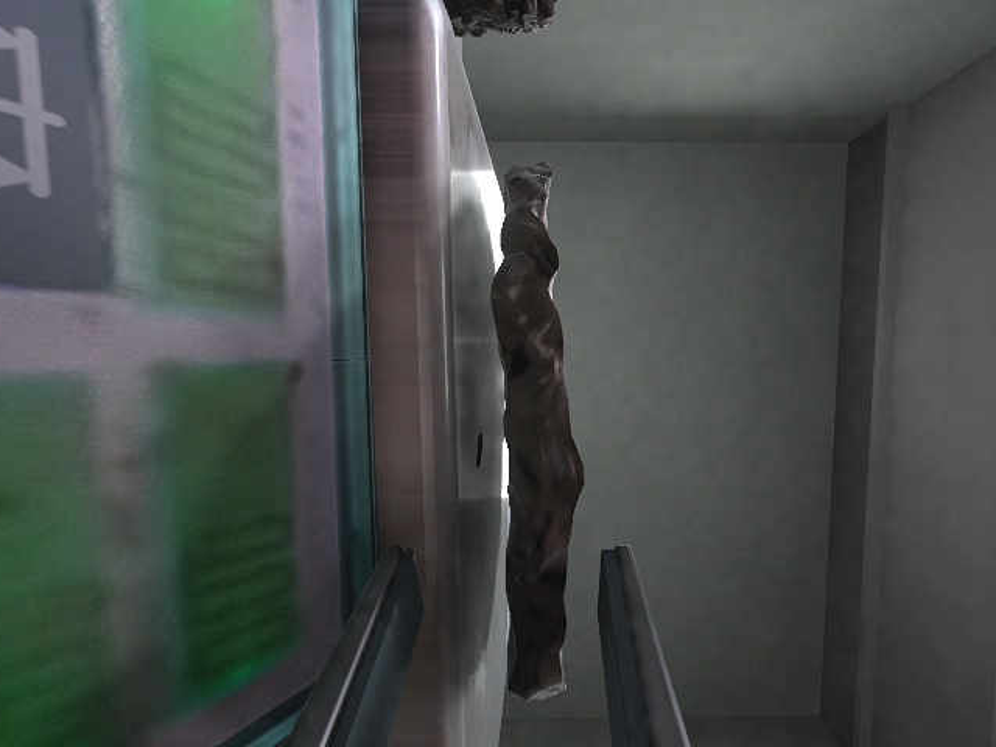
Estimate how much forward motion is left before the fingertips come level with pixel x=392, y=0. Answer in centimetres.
7.0 cm
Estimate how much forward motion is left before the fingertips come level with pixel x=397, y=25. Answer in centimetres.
6.8 cm
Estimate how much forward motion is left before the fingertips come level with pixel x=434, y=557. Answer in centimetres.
2.0 cm
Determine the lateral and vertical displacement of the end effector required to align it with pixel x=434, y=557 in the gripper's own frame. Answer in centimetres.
2.4 cm to the left, 1.3 cm down
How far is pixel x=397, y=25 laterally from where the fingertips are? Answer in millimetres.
31 mm to the left
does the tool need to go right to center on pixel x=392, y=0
No
